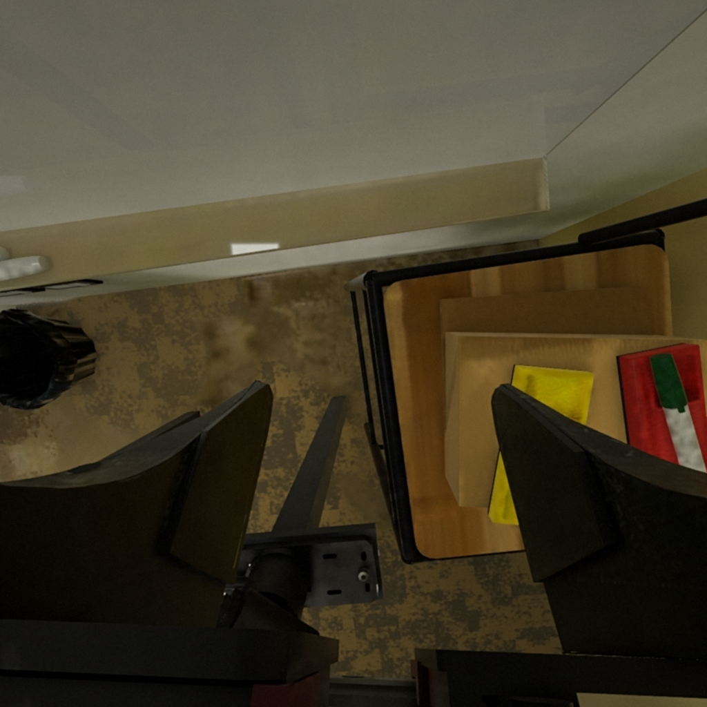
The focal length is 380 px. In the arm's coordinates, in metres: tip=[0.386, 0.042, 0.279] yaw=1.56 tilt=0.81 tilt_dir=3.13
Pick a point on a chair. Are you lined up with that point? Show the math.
Chair: at (409, 459)
Going straight down, the gripper lands at: (373, 333)
Error right in the picture ≈ 0.042 m
Error up in the picture ≈ -0.143 m
Picture right, in the arm's axes = (cos(yaw), sin(yaw)) = (cos(1.56), sin(1.56)) = (0.011, 1.000)
Picture up, in the arm's axes = (-sin(yaw), cos(yaw)) = (-1.000, 0.011)
Move = error right · picture right + error up · picture up = 0.042 · (0.011, 1.000) + (-0.143) · (-1.000, 0.011) = (0.143, 0.040) m
Target = tip + move = (0.386, 0.042) + (0.143, 0.040) = (0.529, 0.082) m
Length of the move = √(0.143² + 0.040²) = 0.148 m
Lined up (within 0.02 m)? 0.148 ≥ 0.02, so no
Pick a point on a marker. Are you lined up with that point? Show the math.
Marker: at (6, 266)
Going straight down, the gripper lands at: (373, 333)
Error right in the picture ≈ -0.372 m
Error up in the picture ≈ 0.070 m
Picture right, in the arm's axes = (cos(yaw), sin(yaw)) = (cos(1.56), sin(1.56)) = (0.011, 1.000)
Picture up, in the arm's axes = (-sin(yaw), cos(yaw)) = (-1.000, 0.011)
Move = error right · picture right + error up · picture up = -0.372 · (0.011, 1.000) + 0.070 · (-1.000, 0.011) = (-0.074, -0.371) m
Target = tip + move = (0.386, 0.042) + (-0.074, -0.371) = (0.312, -0.329) m
Length of the move = √((-0.074)² + (-0.371)²) = 0.378 m
Lined up (within 0.02 m)? 0.378 ≥ 0.02, so no
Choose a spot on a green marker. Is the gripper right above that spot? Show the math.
Green marker: at (675, 421)
Going straight down, the gripper lands at: (373, 333)
Error right in the picture ≈ 0.244 m
Error up in the picture ≈ -0.063 m
Picture right, in the arm's axes = (cos(yaw), sin(yaw)) = (cos(1.56), sin(1.56)) = (0.011, 1.000)
Picture up, in the arm's axes = (-sin(yaw), cos(yaw)) = (-1.000, 0.011)
Move = error right · picture right + error up · picture up = 0.244 · (0.011, 1.000) + (-0.063) · (-1.000, 0.011) = (0.066, 0.243) m
Target = tip + move = (0.386, 0.042) + (0.066, 0.243) = (0.452, 0.285) m
Length of the move = √(0.066² + 0.243²) = 0.252 m
Lined up (within 0.02 m)? 0.252 ≥ 0.02, so no
